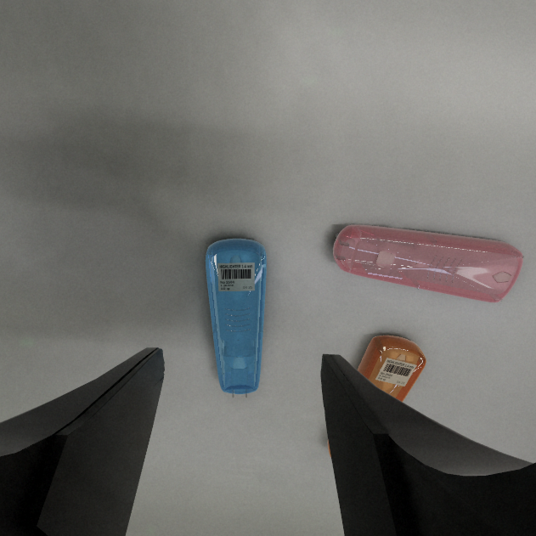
Is the translucent pink case at (432, 251) less than 45 millimeters from where the fingers end? Return JSON. -> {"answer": false}
How far ahead of the fingertips, along the gripper's axis, is the translucent blue case at (230, 330) (millimetres)? Return JSON. -> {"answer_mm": 45}
From where this photo was taken, how far away is the surface at (275, 229) (millimetres)? Return JSON. -> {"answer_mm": 204}
Is the translucent blue case at (230, 330) further left than the gripper is? Return JSON. -> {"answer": true}
Tell me the sideways offset of the surface at (275, 229) relative to the end effector. (in millimetres) Return JSON. Use signs: + is left. -> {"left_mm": -10}
